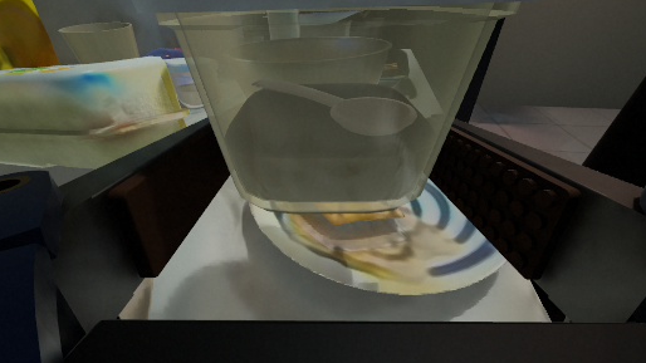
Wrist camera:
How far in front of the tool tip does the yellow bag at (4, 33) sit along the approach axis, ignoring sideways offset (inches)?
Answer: About 8.1 inches.
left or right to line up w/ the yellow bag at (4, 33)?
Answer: Left.
